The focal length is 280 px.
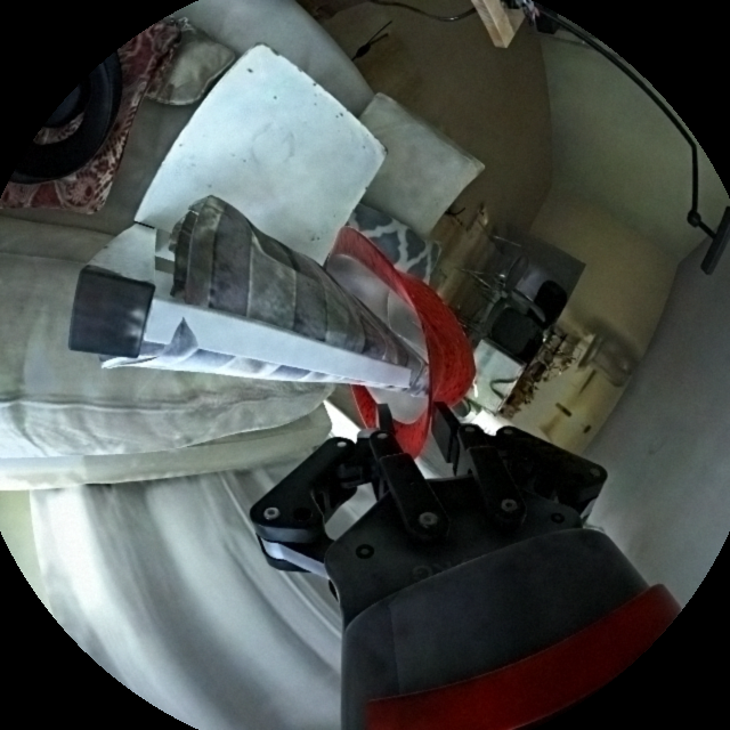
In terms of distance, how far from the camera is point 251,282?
0.358ft

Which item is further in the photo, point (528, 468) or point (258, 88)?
point (258, 88)

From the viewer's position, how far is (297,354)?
0.134 m

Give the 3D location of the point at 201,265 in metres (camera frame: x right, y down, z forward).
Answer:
(-0.061, -0.037, 0.086)

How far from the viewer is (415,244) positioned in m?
0.556

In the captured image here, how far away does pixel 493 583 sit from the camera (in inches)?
1.19

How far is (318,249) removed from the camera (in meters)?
0.369

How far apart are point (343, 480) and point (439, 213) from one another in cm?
65.6

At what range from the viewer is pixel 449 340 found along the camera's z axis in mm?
206

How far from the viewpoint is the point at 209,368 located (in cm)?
11.0

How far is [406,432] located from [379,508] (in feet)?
0.546

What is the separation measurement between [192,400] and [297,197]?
0.284 metres

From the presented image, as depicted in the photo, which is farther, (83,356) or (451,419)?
(83,356)

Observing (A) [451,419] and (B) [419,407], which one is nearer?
(A) [451,419]

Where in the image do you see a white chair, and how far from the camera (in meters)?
[281,156], 0.258 meters

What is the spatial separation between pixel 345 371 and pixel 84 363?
0.948ft

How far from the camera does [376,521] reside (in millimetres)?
74

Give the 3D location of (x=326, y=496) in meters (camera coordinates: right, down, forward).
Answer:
(-0.015, 0.052, 0.099)
